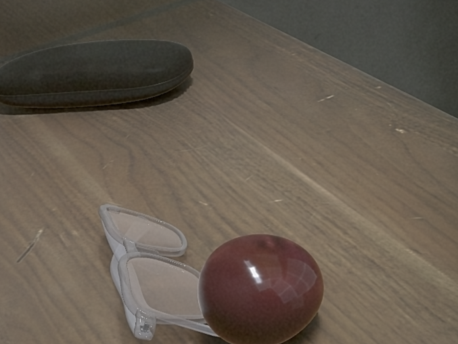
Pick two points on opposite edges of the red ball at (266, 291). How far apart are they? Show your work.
Real size ≈ 5.8 cm
Endpoints: (197, 291), (323, 291)
Size in pixels = 323 - 197 = 126 px
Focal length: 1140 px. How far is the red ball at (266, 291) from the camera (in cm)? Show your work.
Distance from the camera = focal length * real size / size in pixels = 1140 * 5.8 / 126 = 52.5 cm
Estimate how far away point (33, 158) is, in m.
0.80
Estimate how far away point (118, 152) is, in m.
0.78
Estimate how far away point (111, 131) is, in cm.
81.3
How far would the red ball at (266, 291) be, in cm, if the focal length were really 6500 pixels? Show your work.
Distance from the camera = focal length * real size / size in pixels = 6500 * 5.8 / 126 = 299.2 cm
